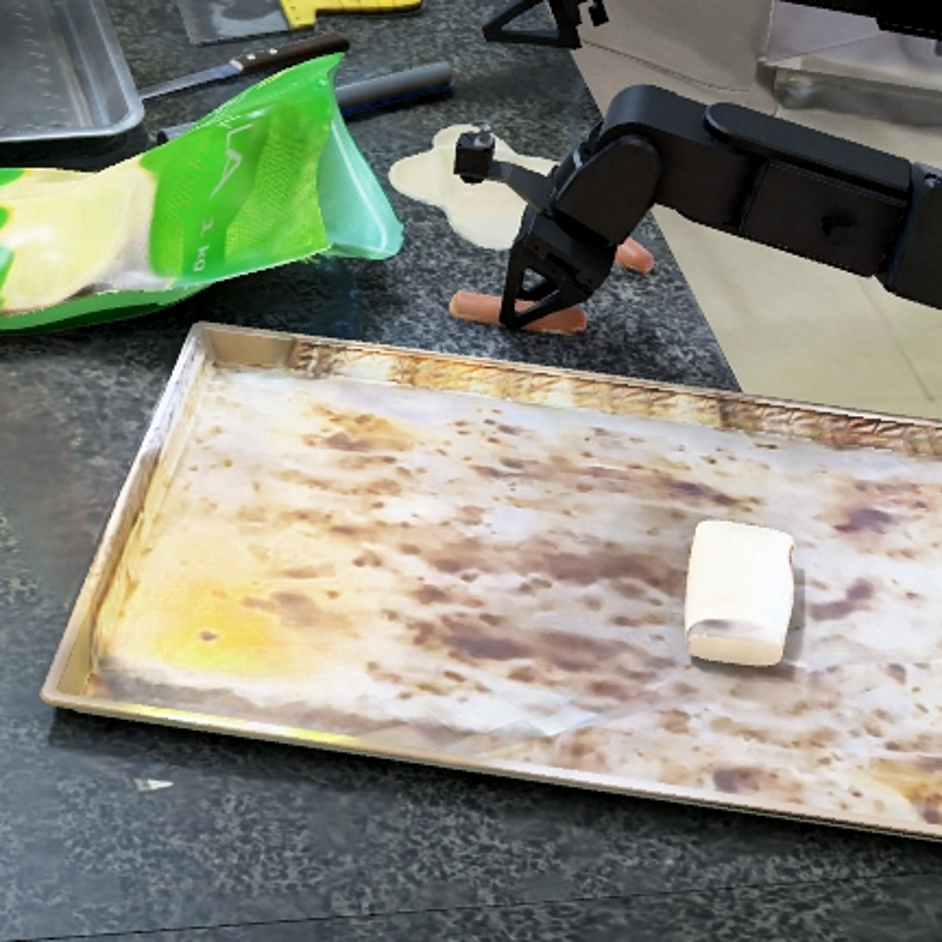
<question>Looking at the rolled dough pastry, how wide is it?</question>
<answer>Around 0.07 meters, I'd say.</answer>
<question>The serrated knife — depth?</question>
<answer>It's 2.47 meters away.</answer>
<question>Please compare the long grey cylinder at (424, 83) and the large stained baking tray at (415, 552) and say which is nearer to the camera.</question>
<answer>The large stained baking tray is nearer the lens.</answer>
